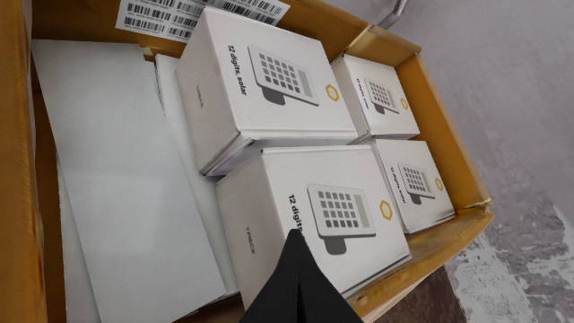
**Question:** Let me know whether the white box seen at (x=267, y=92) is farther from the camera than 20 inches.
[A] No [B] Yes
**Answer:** A

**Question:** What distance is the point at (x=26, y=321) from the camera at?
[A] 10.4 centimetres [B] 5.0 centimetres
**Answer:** A

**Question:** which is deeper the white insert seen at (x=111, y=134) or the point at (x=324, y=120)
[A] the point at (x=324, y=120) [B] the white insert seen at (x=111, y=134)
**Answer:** A

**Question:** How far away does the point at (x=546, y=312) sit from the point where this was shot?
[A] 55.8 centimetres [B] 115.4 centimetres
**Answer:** A

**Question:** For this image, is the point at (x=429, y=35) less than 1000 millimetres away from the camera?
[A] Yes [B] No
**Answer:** A

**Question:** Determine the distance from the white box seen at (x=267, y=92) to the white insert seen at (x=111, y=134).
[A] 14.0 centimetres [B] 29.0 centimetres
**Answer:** A

